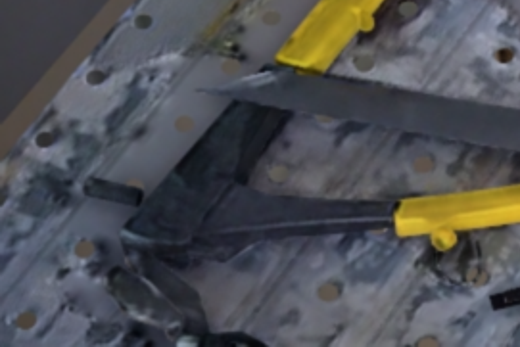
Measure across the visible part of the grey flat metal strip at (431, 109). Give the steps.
Real size ≈ 2.7 cm
Endpoints: (427, 135), (435, 94)
Size in the image = sqrt((435 - 427)^2 + (135 - 94)^2) = 42 px
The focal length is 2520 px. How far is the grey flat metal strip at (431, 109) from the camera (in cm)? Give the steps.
Depth = focal length * real size / size in the image = 2520 * 2.7 / 42 = 162.0 cm
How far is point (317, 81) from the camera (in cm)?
153.8
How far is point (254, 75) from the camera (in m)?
1.538
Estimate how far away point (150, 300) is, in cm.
146.1
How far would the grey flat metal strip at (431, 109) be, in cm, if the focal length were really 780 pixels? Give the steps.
Depth = focal length * real size / size in the image = 780 * 2.7 / 42 = 50.1 cm
